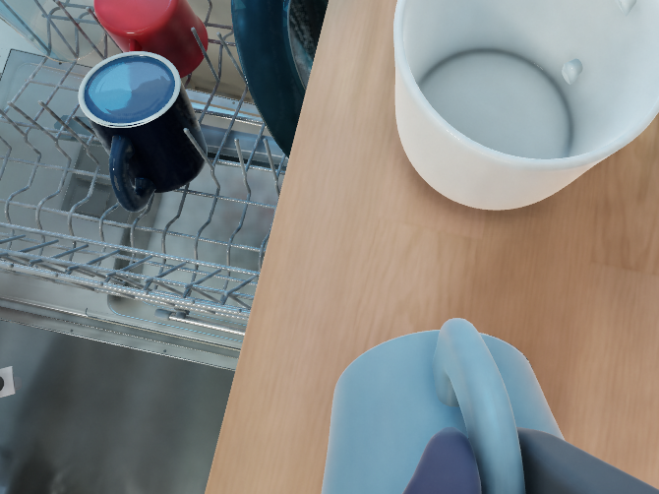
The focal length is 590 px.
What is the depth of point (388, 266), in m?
0.278
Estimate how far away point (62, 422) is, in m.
1.121
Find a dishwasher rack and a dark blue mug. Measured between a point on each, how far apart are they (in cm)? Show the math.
Dishwasher rack: pixel (259, 153), depth ≈ 59.0 cm
Dark blue mug: pixel (144, 154), depth ≈ 50.0 cm
Offset in the image plane ≈ 8.1 cm
Depth offset = 59.0 - 50.0 = 9.0 cm
Distance = √(offset in the image plane² + depth offset²) = √(8.1² + 9.0²) = 12.1 cm
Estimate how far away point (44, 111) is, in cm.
93.7
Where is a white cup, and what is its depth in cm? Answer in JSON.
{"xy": [561, 29], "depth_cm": 27.0}
